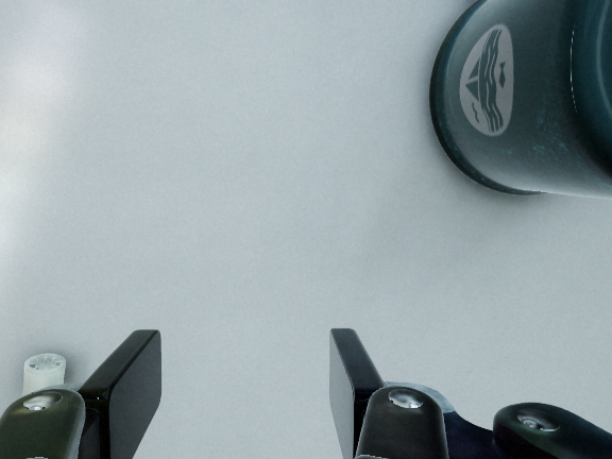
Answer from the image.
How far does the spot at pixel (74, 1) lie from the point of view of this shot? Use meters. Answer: 0.194m.
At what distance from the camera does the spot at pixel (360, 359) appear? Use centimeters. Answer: Roughly 9.3cm.
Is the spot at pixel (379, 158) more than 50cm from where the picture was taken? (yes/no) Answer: no
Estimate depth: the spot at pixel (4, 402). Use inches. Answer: Somewhere near 8.8in.
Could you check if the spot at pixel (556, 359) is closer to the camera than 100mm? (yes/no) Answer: no
